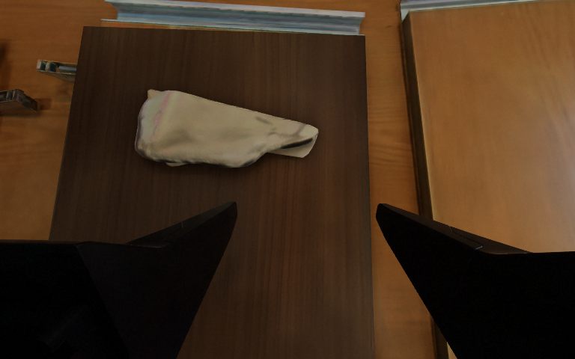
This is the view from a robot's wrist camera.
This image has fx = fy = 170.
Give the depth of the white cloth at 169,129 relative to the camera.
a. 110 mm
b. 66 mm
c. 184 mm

c

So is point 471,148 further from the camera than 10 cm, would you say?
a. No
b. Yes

b

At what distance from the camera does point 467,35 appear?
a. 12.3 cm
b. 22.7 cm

b

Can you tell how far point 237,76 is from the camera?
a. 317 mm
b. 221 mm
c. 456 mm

b

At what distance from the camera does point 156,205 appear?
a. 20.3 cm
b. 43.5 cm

a

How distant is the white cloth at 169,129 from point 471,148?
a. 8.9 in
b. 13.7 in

b

